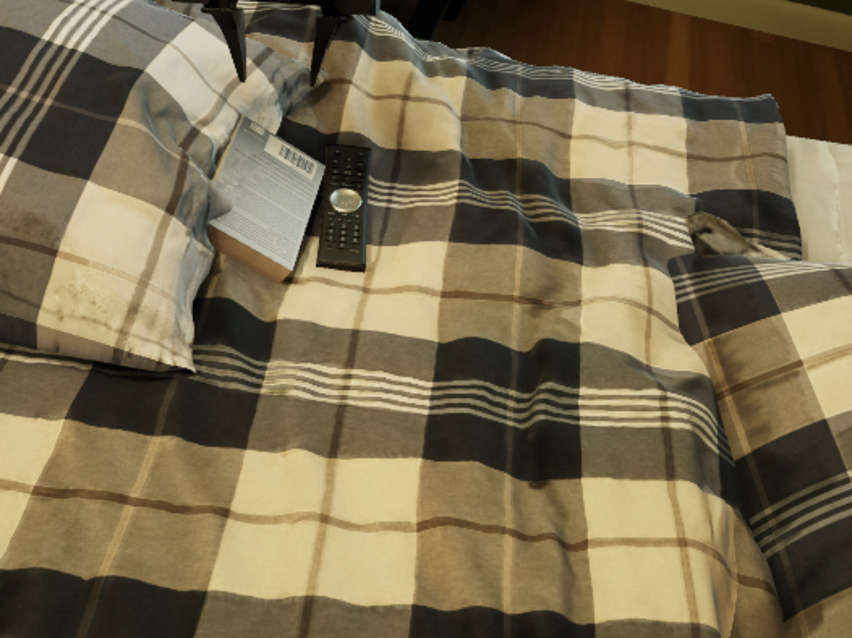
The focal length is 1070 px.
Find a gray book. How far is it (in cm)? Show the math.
Pixel: (253, 229)
Endpoints: (213, 175), (305, 223)
Size in pixels = √((305 - 213)² + (223 - 175)²) = 104 px
True size ≈ 10.4 cm
Depth = focal length · true size / size in pixels = 1070 · 10.4 / 104 = 107.0 cm
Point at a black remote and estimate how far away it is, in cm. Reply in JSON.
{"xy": [344, 170], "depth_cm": 118.9}
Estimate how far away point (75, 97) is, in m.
0.981
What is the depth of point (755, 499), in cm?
95.2
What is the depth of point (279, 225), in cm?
108.1
